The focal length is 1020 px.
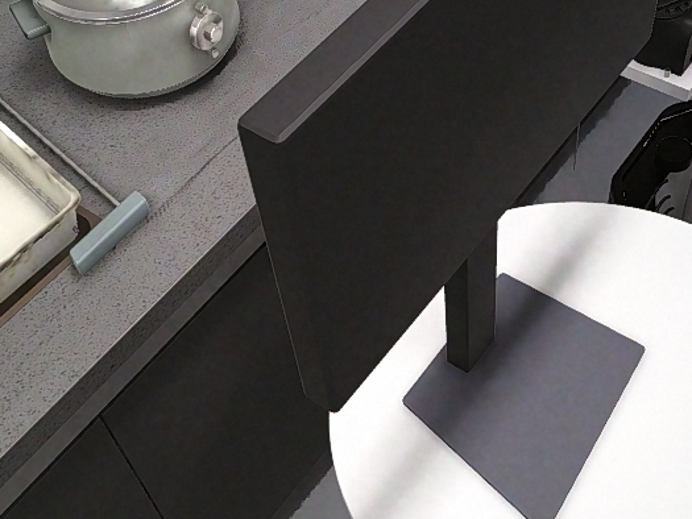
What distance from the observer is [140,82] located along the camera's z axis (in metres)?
1.248

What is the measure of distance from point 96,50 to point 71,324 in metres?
0.337

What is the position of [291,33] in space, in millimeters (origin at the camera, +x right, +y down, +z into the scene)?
(-70, -295, 1342)

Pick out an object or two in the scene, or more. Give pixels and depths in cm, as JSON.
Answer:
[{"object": "monitor", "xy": [447, 131], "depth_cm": 74.2}]

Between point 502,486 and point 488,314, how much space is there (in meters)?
0.190

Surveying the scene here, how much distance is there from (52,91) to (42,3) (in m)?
0.141

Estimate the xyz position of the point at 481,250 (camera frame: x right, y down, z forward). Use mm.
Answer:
(137, -9, 1024)

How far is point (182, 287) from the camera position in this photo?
1130 mm

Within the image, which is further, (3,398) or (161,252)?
(161,252)

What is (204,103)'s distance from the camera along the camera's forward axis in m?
1.278

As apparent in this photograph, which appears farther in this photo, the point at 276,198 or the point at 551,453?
the point at 551,453

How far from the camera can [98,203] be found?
3.919ft

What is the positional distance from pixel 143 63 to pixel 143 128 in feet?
0.261

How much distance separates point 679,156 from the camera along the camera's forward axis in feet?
6.259

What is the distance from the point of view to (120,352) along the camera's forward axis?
1091 mm

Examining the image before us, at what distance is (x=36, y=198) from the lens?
47.38 inches

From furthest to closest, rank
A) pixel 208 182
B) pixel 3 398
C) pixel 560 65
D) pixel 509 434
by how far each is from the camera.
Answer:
pixel 208 182
pixel 509 434
pixel 3 398
pixel 560 65

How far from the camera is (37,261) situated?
1.131 metres
